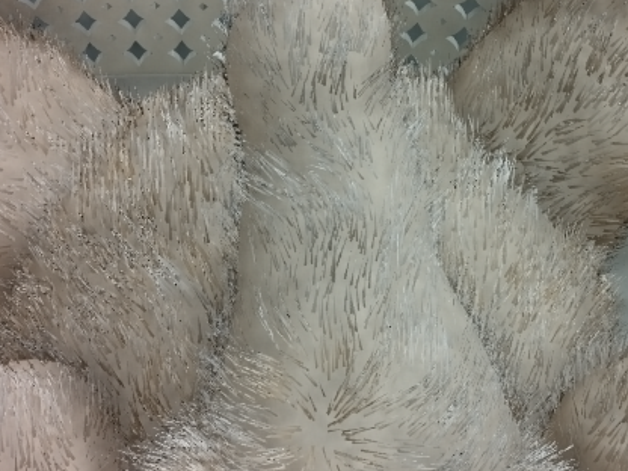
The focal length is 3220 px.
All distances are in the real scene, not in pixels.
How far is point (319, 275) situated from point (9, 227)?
0.11 metres

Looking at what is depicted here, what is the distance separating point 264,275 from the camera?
597 millimetres

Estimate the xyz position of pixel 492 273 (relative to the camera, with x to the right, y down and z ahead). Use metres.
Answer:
(0.037, 0.008, 0.663)

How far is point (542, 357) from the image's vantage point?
2.165 feet

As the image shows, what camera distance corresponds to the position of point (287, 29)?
589 mm

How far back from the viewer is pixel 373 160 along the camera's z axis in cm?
59.7

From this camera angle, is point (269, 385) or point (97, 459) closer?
point (269, 385)

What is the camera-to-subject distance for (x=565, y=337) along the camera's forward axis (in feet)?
2.20

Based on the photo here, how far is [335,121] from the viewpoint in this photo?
1.947 feet

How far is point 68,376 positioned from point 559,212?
0.364 feet

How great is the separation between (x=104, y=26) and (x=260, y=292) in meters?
0.15

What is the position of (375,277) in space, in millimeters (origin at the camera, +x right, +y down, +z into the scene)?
(11, 8, 597)

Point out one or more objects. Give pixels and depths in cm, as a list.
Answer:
- plush toy (317, 335): 59.4 cm

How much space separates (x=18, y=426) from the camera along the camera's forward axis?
25.18 inches

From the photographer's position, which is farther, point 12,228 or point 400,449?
point 12,228

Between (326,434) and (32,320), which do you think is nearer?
(326,434)

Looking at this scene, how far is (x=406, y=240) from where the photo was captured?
0.60m

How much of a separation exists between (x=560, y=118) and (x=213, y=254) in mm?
80
